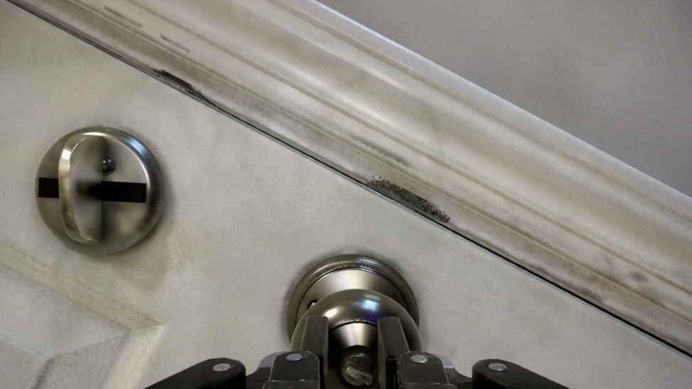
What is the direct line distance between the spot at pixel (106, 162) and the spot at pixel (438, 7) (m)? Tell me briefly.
Estimated: 0.187 metres.
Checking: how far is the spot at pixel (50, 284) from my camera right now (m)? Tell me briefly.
0.235 metres.
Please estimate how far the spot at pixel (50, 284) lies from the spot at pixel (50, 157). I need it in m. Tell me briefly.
Approximately 0.068 metres.
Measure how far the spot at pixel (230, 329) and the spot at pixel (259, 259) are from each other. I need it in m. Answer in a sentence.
They're about 0.038 metres apart.
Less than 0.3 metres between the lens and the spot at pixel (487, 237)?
yes
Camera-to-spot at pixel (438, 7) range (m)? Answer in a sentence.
That's 0.246 metres.
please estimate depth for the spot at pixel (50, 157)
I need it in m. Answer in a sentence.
I'd say 0.218 metres.
